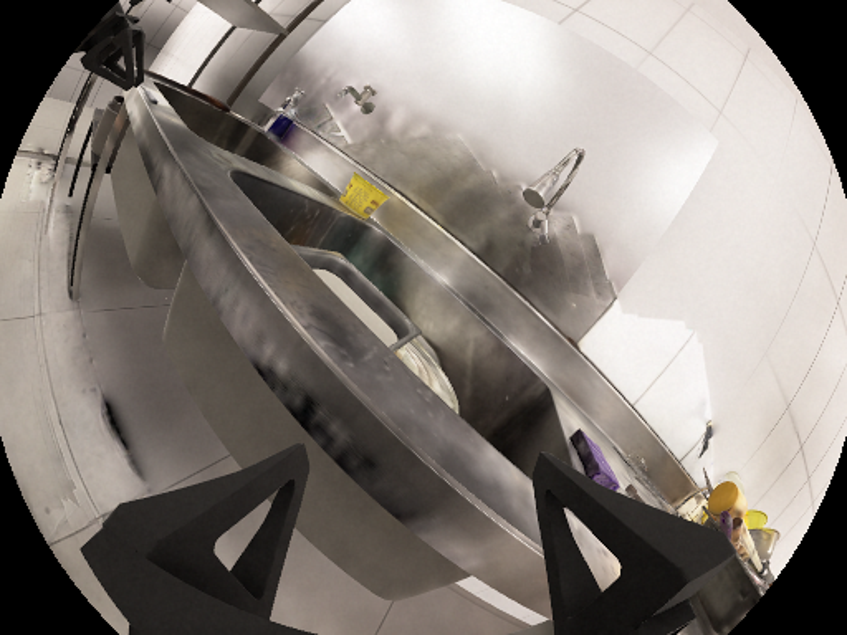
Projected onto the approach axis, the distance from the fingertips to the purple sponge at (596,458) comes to twenty centimetres.
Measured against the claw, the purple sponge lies right.
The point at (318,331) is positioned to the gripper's left.
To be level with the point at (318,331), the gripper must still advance ten centimetres.
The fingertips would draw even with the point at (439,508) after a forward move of three centimetres.
